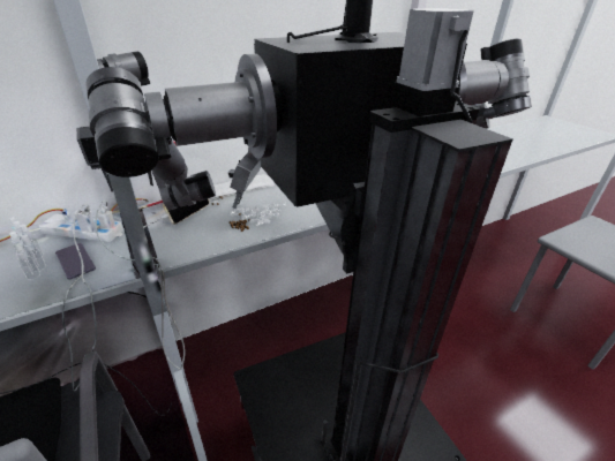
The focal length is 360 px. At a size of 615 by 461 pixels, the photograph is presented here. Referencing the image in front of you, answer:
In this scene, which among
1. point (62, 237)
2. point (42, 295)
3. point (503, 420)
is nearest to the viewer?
point (42, 295)

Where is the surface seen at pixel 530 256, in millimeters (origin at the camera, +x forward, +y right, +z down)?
(2249, 1359, 159)

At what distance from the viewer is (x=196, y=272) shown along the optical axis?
1.499 metres

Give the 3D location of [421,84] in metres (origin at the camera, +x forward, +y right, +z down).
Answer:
(0.431, 0.135, -0.174)

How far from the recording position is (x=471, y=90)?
0.680 m

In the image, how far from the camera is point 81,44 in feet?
1.995

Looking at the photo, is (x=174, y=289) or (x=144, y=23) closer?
(x=144, y=23)

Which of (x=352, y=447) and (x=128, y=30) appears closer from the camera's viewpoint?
(x=352, y=447)

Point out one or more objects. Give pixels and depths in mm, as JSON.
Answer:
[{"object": "small spray bottle", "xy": [29, 265], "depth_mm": 869}]

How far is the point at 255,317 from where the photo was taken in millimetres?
1769

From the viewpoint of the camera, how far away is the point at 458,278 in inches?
20.77

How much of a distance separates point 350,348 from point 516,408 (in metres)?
1.141

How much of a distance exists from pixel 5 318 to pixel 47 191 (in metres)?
0.439

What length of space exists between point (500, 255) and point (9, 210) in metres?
2.417

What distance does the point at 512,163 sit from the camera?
1580 millimetres

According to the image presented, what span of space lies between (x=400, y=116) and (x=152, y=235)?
2.818 ft

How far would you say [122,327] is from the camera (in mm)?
1451

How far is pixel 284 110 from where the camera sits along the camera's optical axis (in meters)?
0.535
